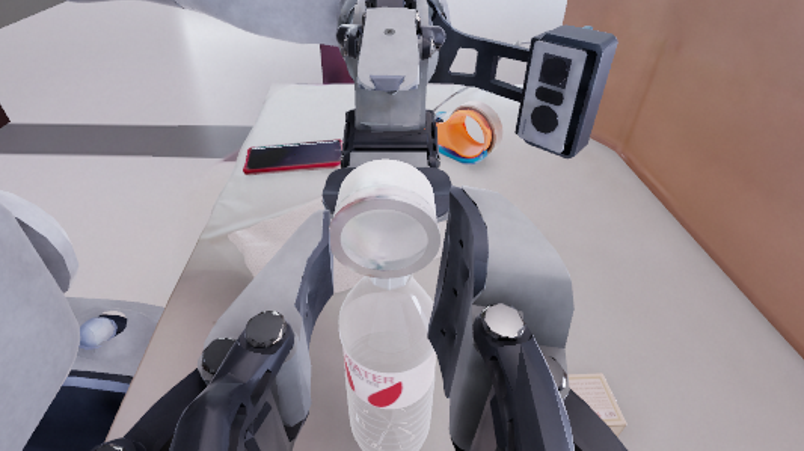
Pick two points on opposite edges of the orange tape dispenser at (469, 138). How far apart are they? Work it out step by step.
True size: about 10.5 cm
Endpoints: (469, 101), (469, 164)
Size in pixels = 164 - 101 = 63 px
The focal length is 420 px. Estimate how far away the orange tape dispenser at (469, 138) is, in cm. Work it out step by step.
Depth = focal length * true size / size in pixels = 420 * 10.5 / 63 = 70.0 cm
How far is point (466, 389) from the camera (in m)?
0.085
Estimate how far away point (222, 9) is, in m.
0.356
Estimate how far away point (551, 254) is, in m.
0.084
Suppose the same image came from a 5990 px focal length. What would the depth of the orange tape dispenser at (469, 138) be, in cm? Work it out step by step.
Depth = focal length * true size / size in pixels = 5990 * 10.5 / 63 = 998.3 cm
